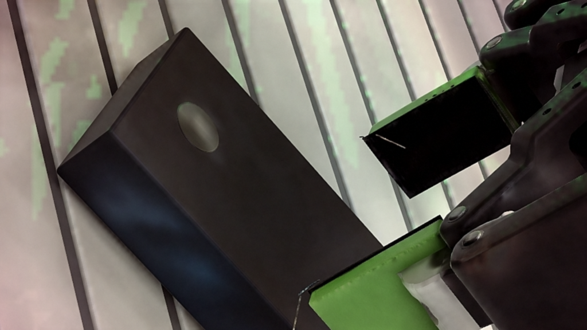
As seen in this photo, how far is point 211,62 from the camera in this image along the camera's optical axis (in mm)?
415

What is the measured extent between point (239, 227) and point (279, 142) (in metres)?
0.040

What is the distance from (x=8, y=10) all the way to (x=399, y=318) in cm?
12.9

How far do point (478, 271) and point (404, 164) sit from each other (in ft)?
0.390

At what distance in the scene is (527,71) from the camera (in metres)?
0.407

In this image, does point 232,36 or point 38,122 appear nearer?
point 38,122

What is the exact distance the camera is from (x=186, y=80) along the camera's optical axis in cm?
40.2

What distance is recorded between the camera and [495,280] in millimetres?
315

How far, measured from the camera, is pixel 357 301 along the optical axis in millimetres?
356

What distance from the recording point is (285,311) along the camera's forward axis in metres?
0.384

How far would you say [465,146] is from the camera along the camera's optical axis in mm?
426

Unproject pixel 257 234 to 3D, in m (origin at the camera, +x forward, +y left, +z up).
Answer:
(0.391, 0.009, -0.017)

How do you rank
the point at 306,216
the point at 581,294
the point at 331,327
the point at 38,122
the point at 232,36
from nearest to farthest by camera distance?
the point at 581,294 < the point at 331,327 < the point at 38,122 < the point at 306,216 < the point at 232,36

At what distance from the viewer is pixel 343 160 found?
1.588 ft

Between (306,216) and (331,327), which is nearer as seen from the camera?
(331,327)

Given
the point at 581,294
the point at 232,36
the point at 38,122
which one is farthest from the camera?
the point at 232,36

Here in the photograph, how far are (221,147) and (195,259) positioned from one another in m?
0.033

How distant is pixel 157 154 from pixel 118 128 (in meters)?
0.012

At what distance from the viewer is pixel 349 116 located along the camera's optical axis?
0.500 metres

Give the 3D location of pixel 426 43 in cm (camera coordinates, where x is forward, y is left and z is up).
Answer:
(56.8, -4.8, 4.4)

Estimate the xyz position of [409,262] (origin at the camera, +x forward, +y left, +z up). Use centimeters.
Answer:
(34.9, -2.6, -2.2)

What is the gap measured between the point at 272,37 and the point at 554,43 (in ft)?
0.396

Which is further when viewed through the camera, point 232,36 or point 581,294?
point 232,36
